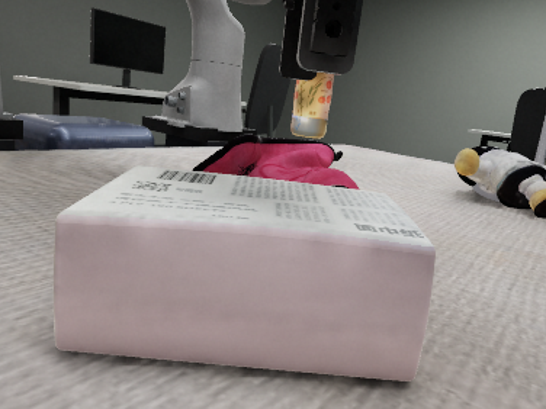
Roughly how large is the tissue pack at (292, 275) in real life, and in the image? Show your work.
Actual size ≈ 13.4 cm
Opposite edges: (53, 253), (432, 288)
Size in pixels = sqrt((432 - 53)^2 + (288 - 253)^2) = 381 px
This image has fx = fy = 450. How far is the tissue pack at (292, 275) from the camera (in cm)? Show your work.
Distance = focal length * actual size / size in pixels = 450 * 13.4 / 381 = 15.8 cm
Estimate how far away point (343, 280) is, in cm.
16.0
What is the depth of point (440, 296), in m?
0.26
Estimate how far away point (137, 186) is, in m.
0.19
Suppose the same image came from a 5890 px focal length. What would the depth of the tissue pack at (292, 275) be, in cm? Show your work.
Distance = focal length * actual size / size in pixels = 5890 * 13.4 / 381 = 207.2 cm
